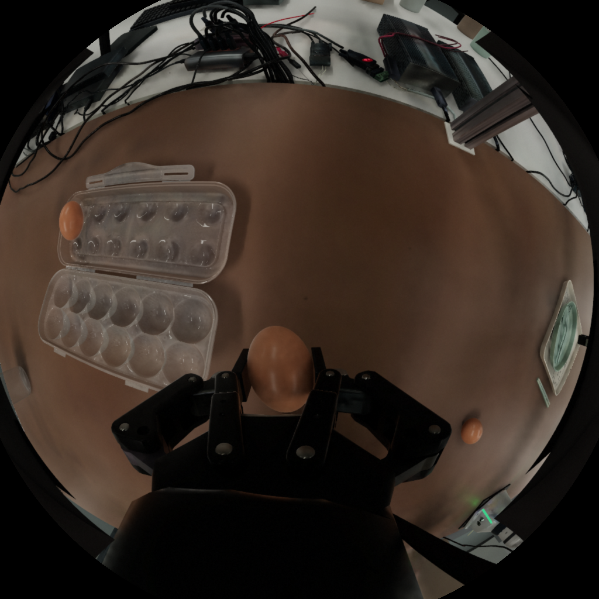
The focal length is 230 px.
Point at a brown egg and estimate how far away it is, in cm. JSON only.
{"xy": [283, 350], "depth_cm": 12.8}
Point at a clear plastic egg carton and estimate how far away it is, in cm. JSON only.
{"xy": [183, 220], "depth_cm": 22.8}
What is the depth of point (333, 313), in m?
0.258
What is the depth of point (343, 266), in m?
0.253
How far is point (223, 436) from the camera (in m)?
0.064
